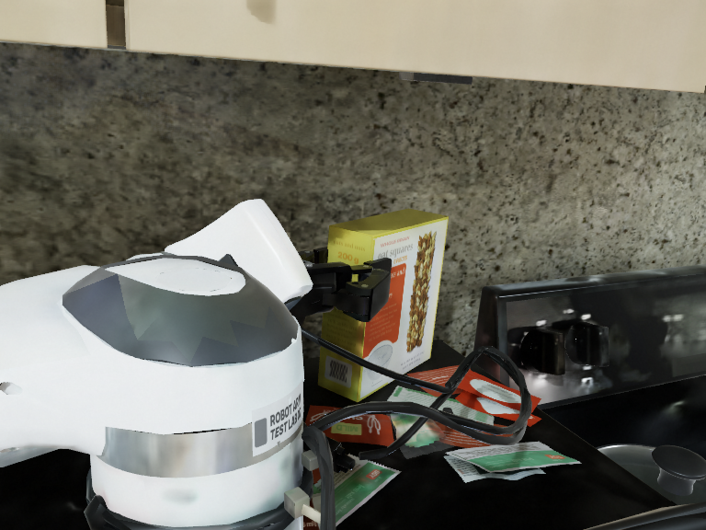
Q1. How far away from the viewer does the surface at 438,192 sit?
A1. 73.7 centimeters

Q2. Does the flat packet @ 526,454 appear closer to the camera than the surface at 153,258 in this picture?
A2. no

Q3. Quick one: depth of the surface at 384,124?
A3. 68.2 centimeters

